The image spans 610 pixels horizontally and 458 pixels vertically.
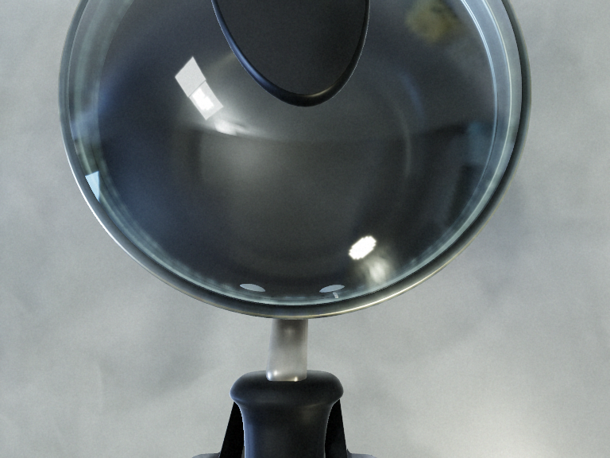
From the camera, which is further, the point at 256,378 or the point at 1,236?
the point at 1,236

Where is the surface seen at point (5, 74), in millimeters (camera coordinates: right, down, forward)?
(-214, -110, 230)

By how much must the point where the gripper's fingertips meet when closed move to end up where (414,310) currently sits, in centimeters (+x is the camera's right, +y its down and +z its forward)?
(7.3, -2.3, 6.2)

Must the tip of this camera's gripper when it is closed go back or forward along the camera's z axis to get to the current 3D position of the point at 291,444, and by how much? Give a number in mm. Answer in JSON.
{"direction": "back", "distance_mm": 38}

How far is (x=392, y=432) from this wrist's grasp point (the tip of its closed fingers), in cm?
9.3

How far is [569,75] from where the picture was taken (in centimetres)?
20.2

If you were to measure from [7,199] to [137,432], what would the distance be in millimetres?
178

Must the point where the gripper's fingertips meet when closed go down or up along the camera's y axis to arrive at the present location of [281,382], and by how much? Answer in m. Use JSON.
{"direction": "up", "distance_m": 0.023}

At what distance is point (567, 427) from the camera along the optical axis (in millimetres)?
182

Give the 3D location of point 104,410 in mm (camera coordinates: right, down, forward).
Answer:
(-125, 114, 201)

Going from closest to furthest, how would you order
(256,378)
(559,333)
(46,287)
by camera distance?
1. (256,378)
2. (559,333)
3. (46,287)

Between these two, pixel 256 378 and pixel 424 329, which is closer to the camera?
pixel 256 378

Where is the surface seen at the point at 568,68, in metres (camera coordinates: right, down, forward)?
(0.166, -0.101, 0.203)

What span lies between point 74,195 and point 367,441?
0.801ft

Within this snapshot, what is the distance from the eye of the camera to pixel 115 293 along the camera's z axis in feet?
0.684

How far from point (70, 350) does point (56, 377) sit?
0.019m

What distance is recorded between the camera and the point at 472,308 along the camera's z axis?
19.2 cm

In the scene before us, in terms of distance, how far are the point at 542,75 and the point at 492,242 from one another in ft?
0.365

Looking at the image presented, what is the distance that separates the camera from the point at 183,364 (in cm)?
20.1

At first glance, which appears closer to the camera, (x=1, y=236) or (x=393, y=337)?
(x=393, y=337)

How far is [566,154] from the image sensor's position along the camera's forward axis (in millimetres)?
198

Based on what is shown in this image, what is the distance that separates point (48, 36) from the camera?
0.231 metres

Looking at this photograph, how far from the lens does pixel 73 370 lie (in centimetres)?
20.5

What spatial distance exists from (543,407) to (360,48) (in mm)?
221

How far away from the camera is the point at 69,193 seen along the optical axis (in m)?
0.218

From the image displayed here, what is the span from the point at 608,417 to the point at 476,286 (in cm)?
9.9

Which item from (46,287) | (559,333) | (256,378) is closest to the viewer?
(256,378)
